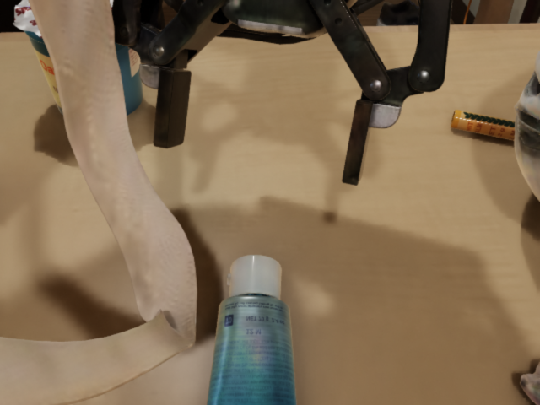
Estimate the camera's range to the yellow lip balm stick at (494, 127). Approximately 442 mm
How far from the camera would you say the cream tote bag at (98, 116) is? Approximately 224 mm
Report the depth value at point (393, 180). Approximately 412 mm
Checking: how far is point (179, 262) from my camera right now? Approximately 219 mm
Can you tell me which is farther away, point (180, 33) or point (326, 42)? Point (326, 42)
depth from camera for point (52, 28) Approximately 198 mm
